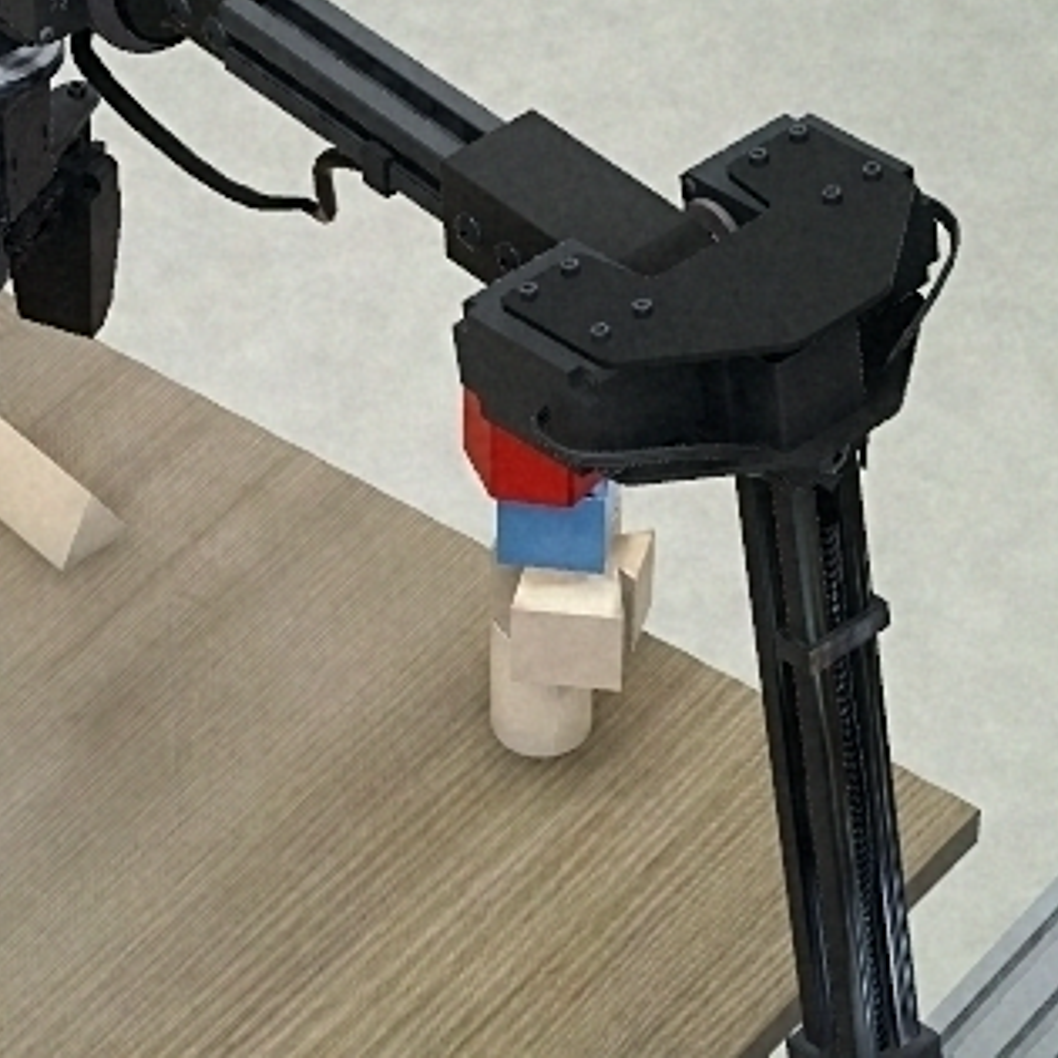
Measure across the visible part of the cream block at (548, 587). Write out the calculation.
Physical span ≈ 4.6 cm
Edges: (491, 587), (651, 587)
Span in the image = 651 - 491 = 160 px
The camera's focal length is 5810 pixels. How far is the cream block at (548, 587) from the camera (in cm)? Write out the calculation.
Depth = focal length * physical span / span in the image = 5810 * 4.6 / 160 = 167.0 cm
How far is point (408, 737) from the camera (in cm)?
169.0
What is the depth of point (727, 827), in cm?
166.3
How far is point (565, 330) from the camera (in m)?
1.244
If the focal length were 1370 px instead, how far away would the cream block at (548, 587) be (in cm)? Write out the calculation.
Depth = focal length * physical span / span in the image = 1370 * 4.6 / 160 = 39.4 cm
